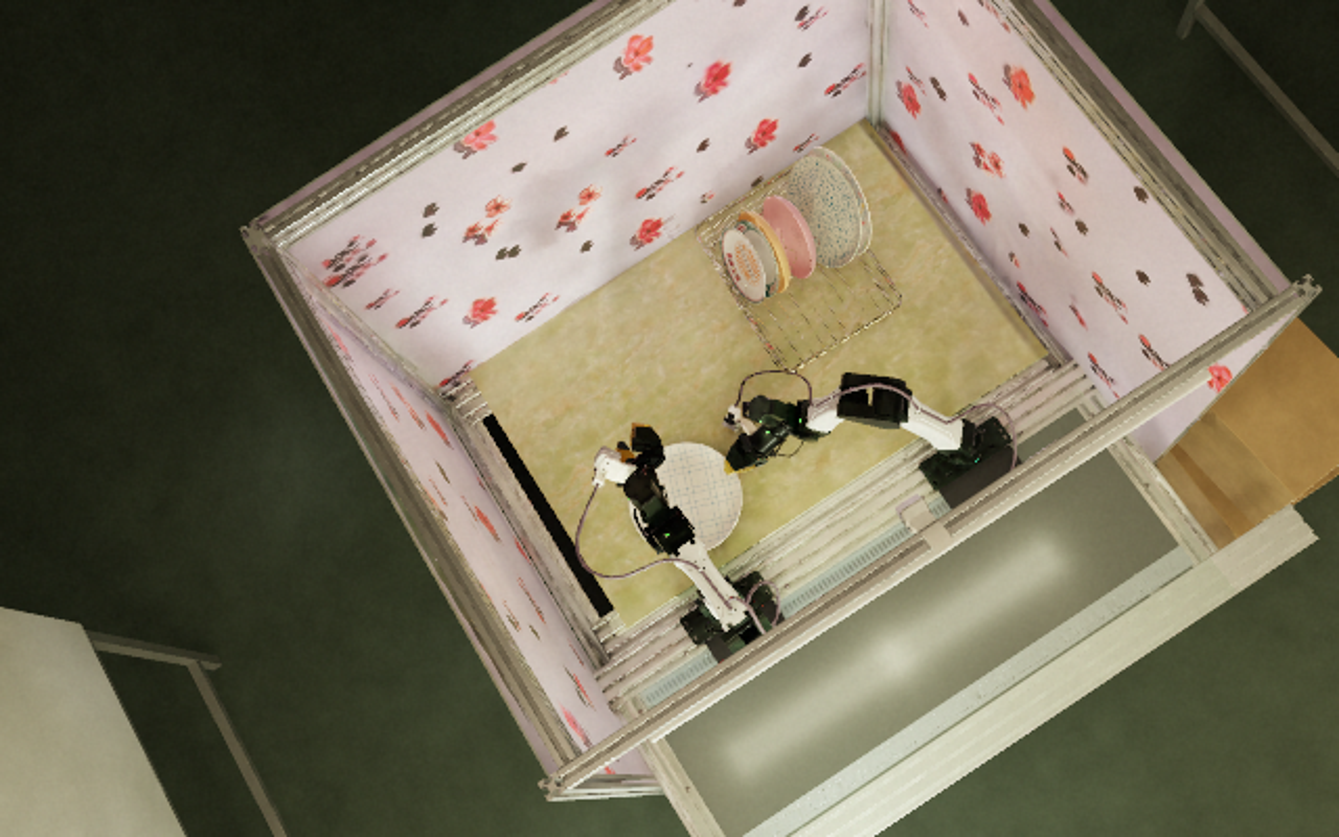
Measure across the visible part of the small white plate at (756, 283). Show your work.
Actual size ≈ 17.6 cm
Edges: (730, 228), (755, 303)
Size in the image = √((755 - 730)² + (303 - 228)²) = 79 px
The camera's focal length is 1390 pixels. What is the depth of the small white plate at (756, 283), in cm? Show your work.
Distance = focal length · actual size / size in the image = 1390 · 17.6 / 79 = 309.7 cm
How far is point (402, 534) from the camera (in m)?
3.94
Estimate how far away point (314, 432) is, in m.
4.05
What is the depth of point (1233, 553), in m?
2.89
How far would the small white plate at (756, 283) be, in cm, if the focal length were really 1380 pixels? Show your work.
Distance = focal length · actual size / size in the image = 1380 · 17.6 / 79 = 307.4 cm
